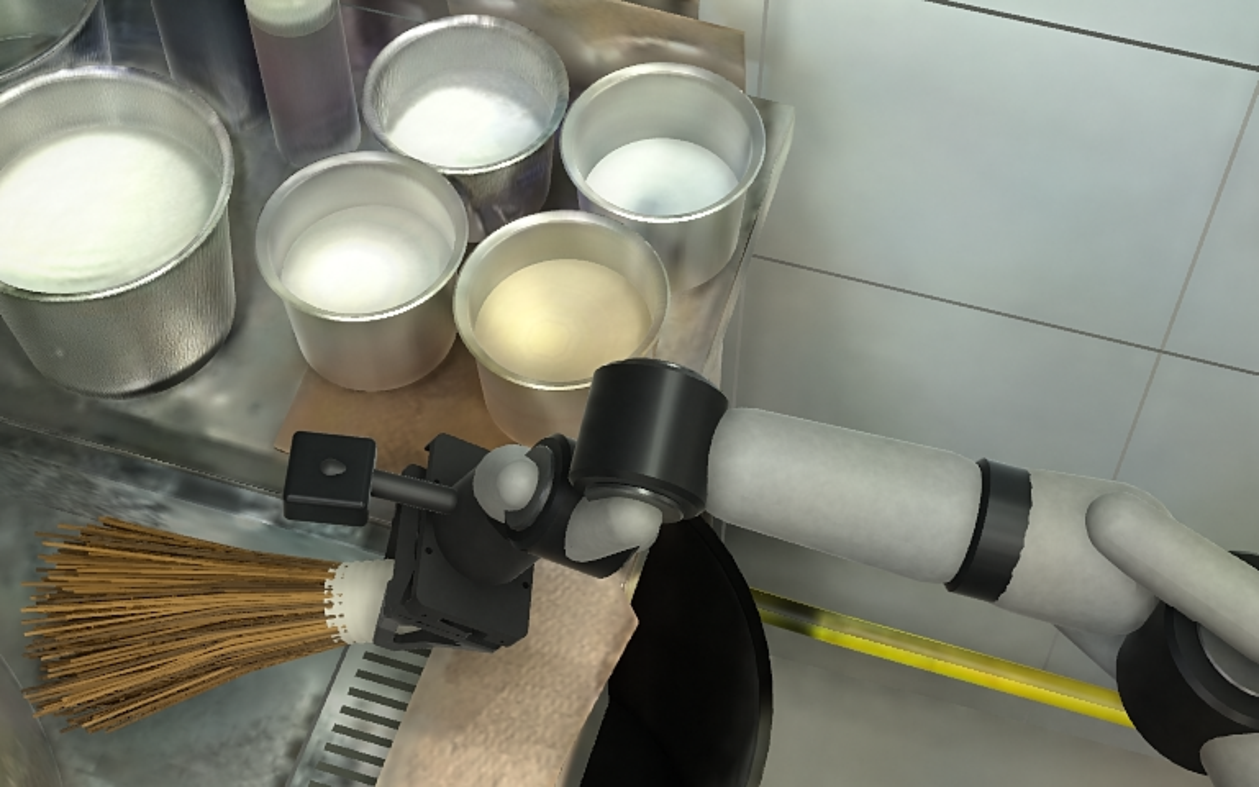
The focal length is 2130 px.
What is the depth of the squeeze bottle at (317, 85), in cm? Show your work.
True size ≈ 5.5 cm
Edges: (265, 95), (352, 80)
Size in the image = sqrt((352 - 265)^2 + (95 - 80)^2) = 88 px
Distance from the camera = focal length * true size / size in the image = 2130 * 5.5 / 88 = 133.1 cm
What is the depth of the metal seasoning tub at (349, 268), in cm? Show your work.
True size ≈ 14.3 cm
Edges: (322, 159), (429, 372)
Size in the image = sqrt((429 - 322)^2 + (372 - 159)^2) = 238 px
Distance from the camera = focal length * true size / size in the image = 2130 * 14.3 / 238 = 128.0 cm
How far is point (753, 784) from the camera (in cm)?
161.5
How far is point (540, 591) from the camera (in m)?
1.225
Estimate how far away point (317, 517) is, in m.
1.049
